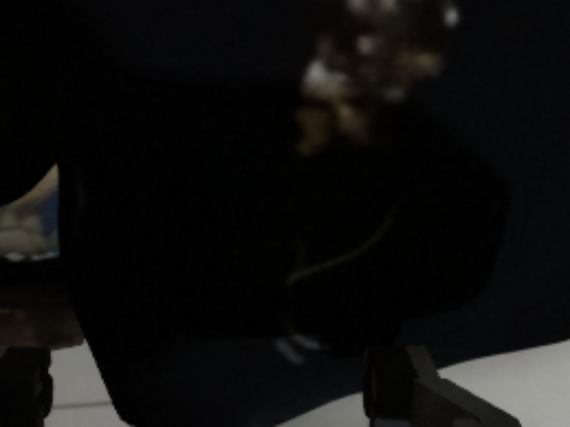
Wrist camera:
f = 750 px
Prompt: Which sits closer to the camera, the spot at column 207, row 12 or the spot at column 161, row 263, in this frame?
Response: The spot at column 207, row 12

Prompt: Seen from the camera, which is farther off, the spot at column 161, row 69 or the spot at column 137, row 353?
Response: The spot at column 137, row 353

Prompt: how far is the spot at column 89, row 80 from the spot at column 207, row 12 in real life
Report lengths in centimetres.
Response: Roughly 3.1 cm

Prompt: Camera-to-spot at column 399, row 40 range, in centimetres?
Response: Roughly 15.9 cm

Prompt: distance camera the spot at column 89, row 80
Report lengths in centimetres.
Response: Roughly 16.1 cm

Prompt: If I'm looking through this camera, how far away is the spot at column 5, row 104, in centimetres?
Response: Roughly 17.1 cm

